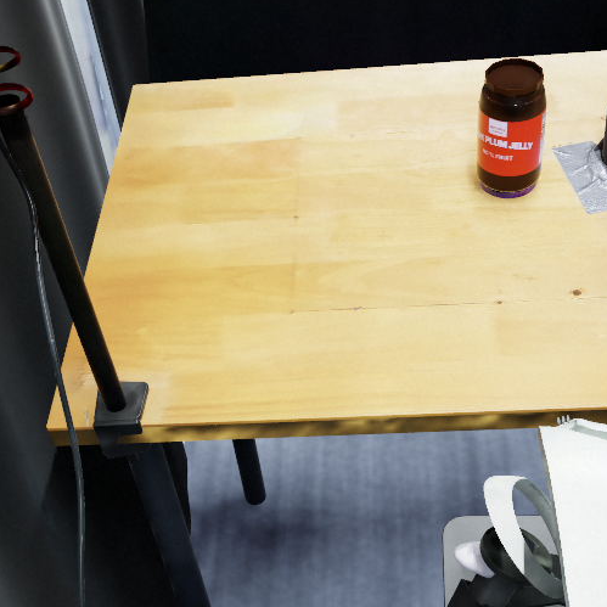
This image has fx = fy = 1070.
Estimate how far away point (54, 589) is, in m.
1.163
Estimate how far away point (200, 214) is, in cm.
122.2
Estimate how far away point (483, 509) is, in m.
1.939
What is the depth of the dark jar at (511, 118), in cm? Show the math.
True size ≈ 14.0 cm
Endpoints: (507, 191), (515, 58)
Size in pixels = √((515 - 507)² + (191 - 58)²) = 133 px
Distance from the camera = focal length × true size / size in pixels = 1070 × 14.0 / 133 = 112.6 cm
